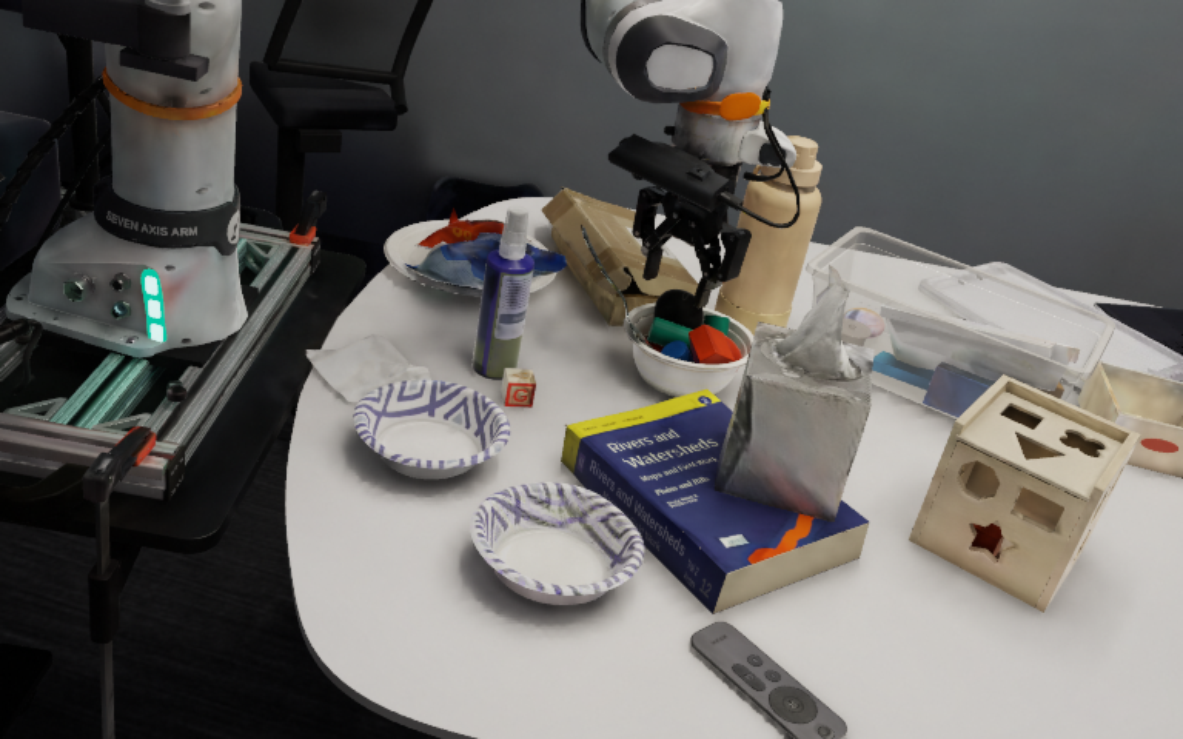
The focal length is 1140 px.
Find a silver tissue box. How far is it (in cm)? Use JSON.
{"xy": [821, 428], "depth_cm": 100.7}
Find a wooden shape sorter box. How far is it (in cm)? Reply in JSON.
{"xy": [1017, 471], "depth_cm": 103.4}
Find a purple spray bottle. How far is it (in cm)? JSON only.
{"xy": [506, 296], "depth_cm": 119.9}
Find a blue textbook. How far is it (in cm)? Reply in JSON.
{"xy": [638, 473], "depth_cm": 106.4}
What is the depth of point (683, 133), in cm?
119.5
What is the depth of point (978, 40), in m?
2.675
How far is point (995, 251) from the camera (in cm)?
292.0
